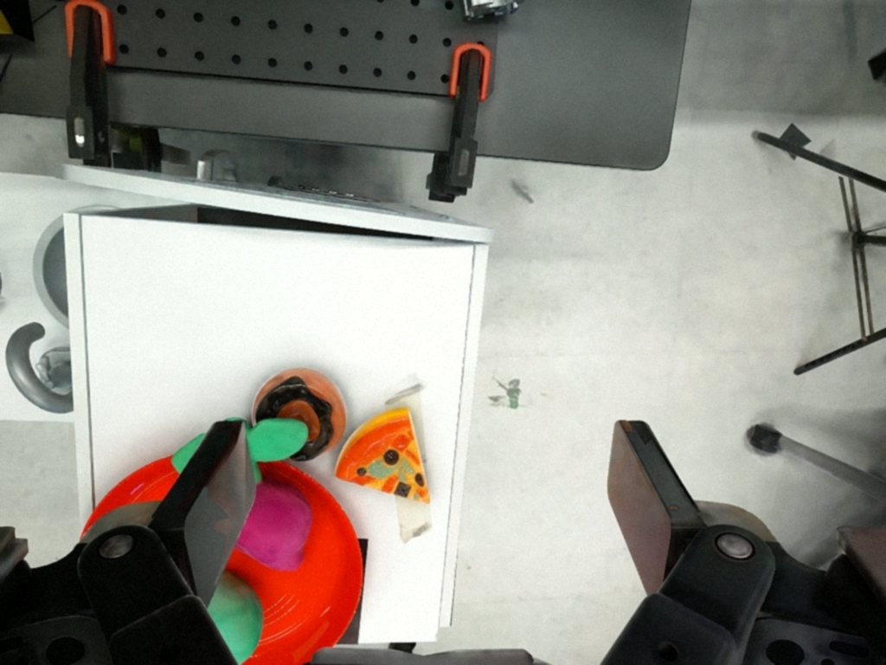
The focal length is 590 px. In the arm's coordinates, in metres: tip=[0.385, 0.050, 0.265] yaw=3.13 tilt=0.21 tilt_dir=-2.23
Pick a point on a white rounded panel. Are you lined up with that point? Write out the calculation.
White rounded panel: pixel (382, 219)
Where the gripper would land: (391, 285)
Gap right in the picture ≈ -0.006 m
Gap up in the picture ≈ 0.043 m
Picture right, in the arm's axes = (cos(yaw), sin(yaw)) = (cos(3.13), sin(3.13)) = (-1.000, 0.012)
Picture up, in the arm's axes = (-sin(yaw), cos(yaw)) = (-0.012, -1.000)
Move = gap right × picture right + gap up × picture up = -0.006 × (-1.000, 0.012) + 0.043 × (-0.012, -1.000) = (0.005, -0.043) m
New position = tip + move = (0.385, 0.050) + (0.005, -0.043) = (0.390, 0.007) m
Length of the move = √(0.005² + (-0.043)²) = 0.043 m
Lined up (within 0.02 m)? 0.043 ≥ 0.02, so no
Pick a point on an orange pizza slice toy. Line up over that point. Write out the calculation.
Orange pizza slice toy: pixel (401, 472)
Where the gripper would land: (391, 285)
Gap right in the picture ≈ 0.004 m
Gap up in the picture ≈ -0.124 m
Picture right, in the arm's axes = (cos(yaw), sin(yaw)) = (cos(3.13), sin(3.13)) = (-1.000, 0.012)
Picture up, in the arm's axes = (-sin(yaw), cos(yaw)) = (-0.012, -1.000)
Move = gap right × picture right + gap up × picture up = 0.004 × (-1.000, 0.012) + (-0.124) × (-0.012, -1.000) = (-0.003, 0.124) m
New position = tip + move = (0.385, 0.050) + (-0.003, 0.124) = (0.382, 0.174) m
Length of the move = √((-0.003)² + 0.124²) = 0.124 m
Lined up before moving (within 0.02 m)? 0.124 ≥ 0.02, so no
